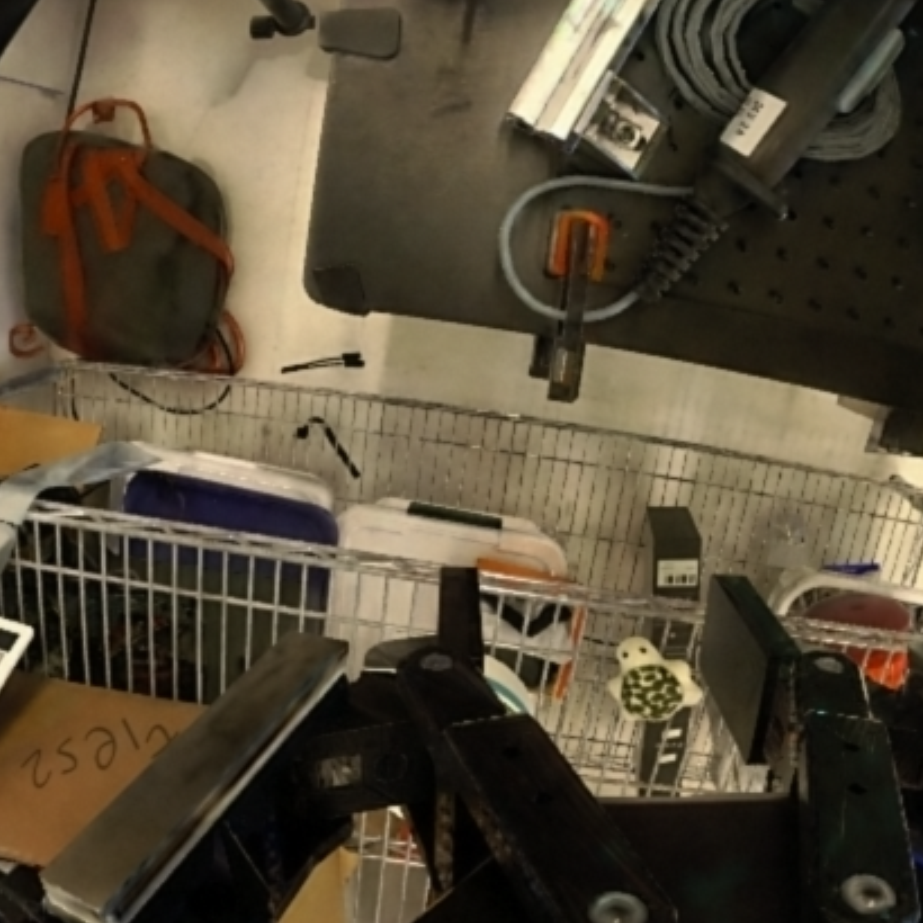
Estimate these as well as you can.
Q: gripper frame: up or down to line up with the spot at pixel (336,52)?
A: up
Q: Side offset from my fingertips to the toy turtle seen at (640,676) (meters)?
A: right: 0.10
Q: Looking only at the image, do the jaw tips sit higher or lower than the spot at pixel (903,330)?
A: lower
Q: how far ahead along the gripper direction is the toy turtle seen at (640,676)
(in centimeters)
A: 35
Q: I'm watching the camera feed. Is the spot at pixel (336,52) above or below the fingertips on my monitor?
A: above
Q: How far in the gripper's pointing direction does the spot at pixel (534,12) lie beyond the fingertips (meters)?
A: 0.35
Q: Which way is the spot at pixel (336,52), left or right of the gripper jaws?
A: left
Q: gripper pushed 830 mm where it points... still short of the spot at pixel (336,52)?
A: no
